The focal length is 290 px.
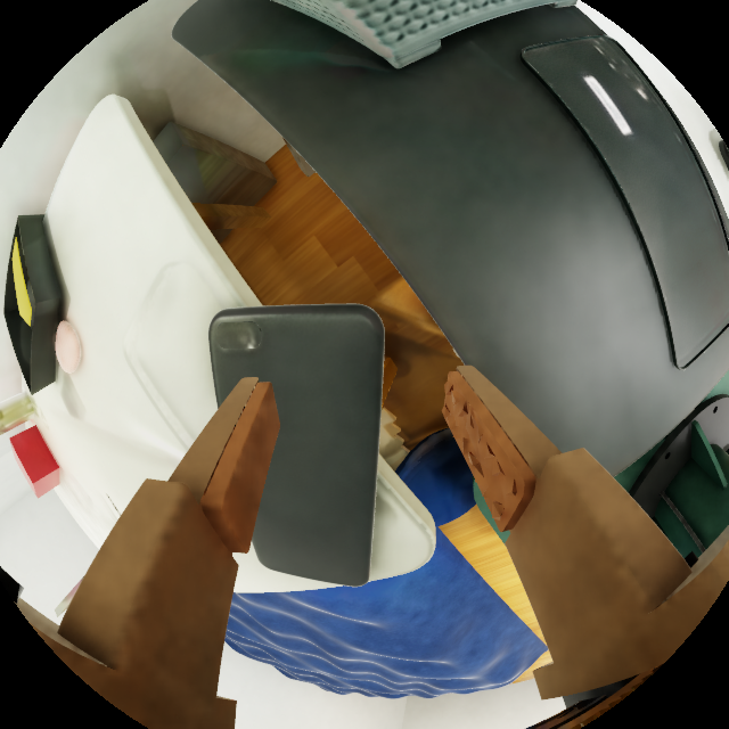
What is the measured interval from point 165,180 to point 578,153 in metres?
0.20

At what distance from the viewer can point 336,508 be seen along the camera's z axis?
13.1cm

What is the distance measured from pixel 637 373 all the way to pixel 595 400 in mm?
29

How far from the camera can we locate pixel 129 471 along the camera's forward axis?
19.3cm

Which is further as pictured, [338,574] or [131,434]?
[131,434]

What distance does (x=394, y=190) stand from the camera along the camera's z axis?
10.0cm

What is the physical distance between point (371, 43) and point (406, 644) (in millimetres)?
947

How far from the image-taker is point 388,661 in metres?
0.58

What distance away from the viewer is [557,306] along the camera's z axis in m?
0.10

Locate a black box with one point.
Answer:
[41,326]

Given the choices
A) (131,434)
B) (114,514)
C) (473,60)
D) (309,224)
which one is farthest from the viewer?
(309,224)

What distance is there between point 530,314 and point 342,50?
15.1 cm

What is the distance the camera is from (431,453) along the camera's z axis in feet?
1.39

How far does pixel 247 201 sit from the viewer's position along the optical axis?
405 mm

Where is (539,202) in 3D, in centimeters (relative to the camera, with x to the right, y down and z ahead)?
(7.0, -6.5, 8.9)

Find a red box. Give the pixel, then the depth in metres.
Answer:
(50, 469), 0.264 metres

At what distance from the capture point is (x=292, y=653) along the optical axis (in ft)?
2.33

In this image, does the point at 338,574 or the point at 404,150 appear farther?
the point at 338,574

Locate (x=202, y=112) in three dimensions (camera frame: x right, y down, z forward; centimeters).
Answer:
(-19.5, -30.3, 21.7)
